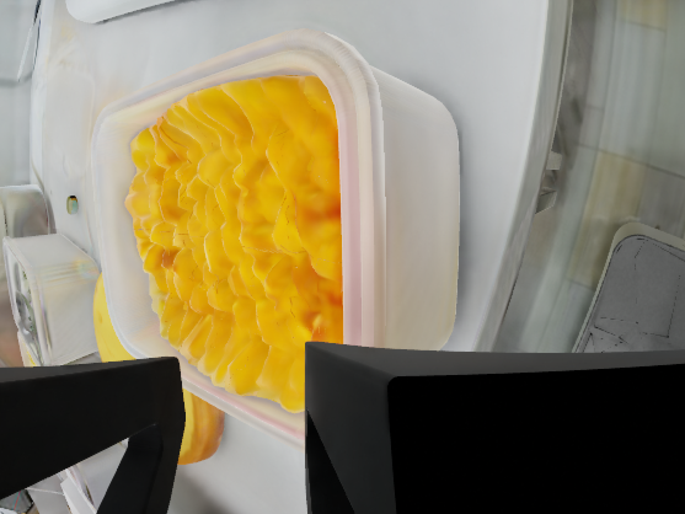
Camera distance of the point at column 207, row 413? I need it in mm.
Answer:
359mm
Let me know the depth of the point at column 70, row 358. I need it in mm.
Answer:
494mm
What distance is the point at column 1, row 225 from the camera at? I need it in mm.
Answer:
562mm
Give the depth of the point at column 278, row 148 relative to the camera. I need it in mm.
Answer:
157mm
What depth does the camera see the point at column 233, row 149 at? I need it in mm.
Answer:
182mm
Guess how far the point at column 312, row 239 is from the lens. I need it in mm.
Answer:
157mm
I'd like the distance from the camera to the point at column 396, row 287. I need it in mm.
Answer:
151mm
